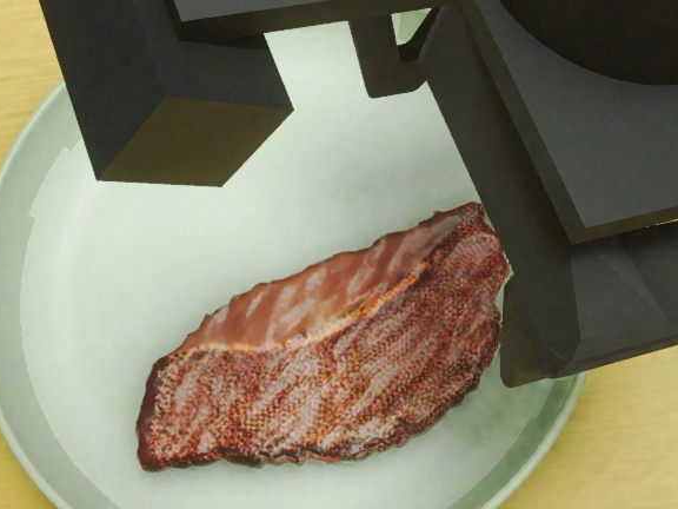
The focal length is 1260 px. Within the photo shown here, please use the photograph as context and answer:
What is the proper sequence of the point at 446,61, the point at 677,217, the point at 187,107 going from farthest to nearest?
the point at 446,61, the point at 677,217, the point at 187,107

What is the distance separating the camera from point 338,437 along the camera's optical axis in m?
0.406

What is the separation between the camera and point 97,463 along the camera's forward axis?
0.420 m

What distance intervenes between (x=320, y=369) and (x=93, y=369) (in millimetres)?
81

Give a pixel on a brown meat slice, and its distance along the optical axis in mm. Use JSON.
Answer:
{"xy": [386, 331], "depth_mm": 416}

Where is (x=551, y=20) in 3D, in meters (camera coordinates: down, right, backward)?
(-0.040, 0.036, -0.215)

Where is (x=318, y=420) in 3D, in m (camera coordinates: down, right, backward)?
(0.054, -0.007, -0.410)

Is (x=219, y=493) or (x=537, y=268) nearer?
(x=537, y=268)

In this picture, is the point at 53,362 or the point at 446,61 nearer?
the point at 446,61

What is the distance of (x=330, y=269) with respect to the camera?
42.4cm

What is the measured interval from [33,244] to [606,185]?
28.1 cm

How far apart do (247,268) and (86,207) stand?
64 millimetres

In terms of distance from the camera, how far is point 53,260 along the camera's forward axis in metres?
0.447

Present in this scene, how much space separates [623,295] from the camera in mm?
219

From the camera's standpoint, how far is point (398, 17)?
0.444 m

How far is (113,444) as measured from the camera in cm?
42.5

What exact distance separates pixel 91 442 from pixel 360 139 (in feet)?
0.461

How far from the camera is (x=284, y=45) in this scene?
0.461 m
